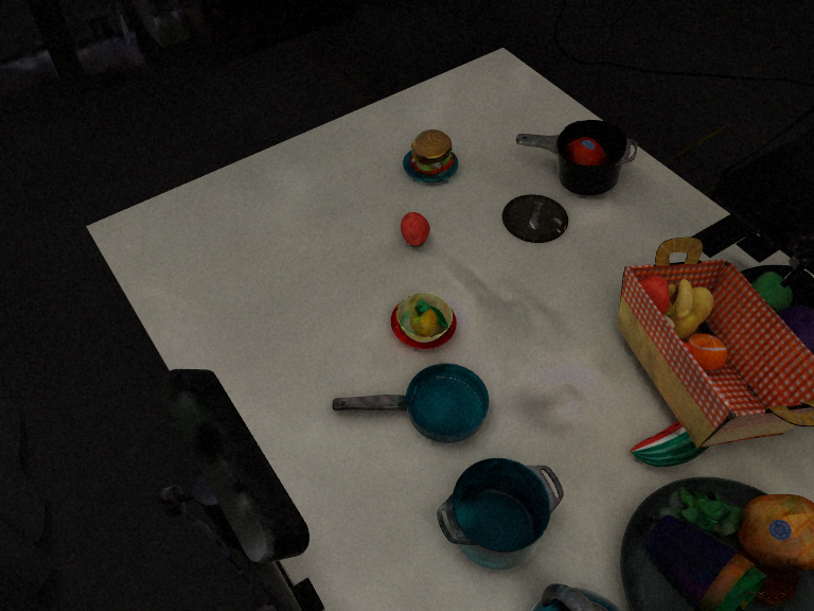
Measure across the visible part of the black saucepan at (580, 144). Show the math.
Real size: about 11.2 cm
Edges: (557, 169), (602, 121)
Size in pixels = sqrt((602 - 557)^2 + (169 - 121)^2) = 66 px
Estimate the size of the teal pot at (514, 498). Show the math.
Real size: about 12.8 cm
Edges: (470, 560), (521, 463)
Size in pixels = sqrt((521 - 470)^2 + (560 - 463)^2) = 110 px
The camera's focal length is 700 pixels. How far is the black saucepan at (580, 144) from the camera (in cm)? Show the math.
Distance = focal length * real size / size in pixels = 700 * 11.2 / 66 = 118.8 cm
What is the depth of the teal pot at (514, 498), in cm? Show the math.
Distance = focal length * real size / size in pixels = 700 * 12.8 / 110 = 81.5 cm
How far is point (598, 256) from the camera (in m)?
1.15
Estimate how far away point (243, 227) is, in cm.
119.2
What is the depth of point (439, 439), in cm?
93.1
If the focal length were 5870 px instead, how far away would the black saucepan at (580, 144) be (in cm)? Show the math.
Distance = focal length * real size / size in pixels = 5870 * 11.2 / 66 = 996.1 cm
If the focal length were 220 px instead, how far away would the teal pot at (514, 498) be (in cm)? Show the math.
Distance = focal length * real size / size in pixels = 220 * 12.8 / 110 = 25.6 cm
